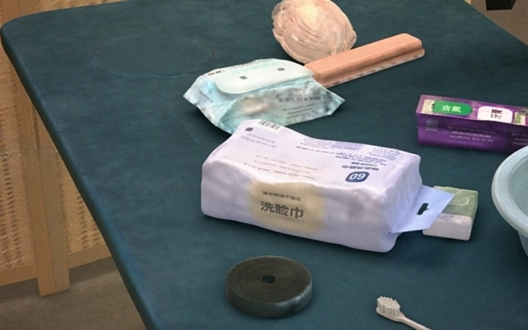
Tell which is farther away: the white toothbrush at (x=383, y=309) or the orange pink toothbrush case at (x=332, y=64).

The orange pink toothbrush case

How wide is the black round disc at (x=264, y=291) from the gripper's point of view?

0.09 meters

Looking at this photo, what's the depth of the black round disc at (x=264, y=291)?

1.26 meters

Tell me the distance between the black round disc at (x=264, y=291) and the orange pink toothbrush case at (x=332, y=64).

0.54 meters

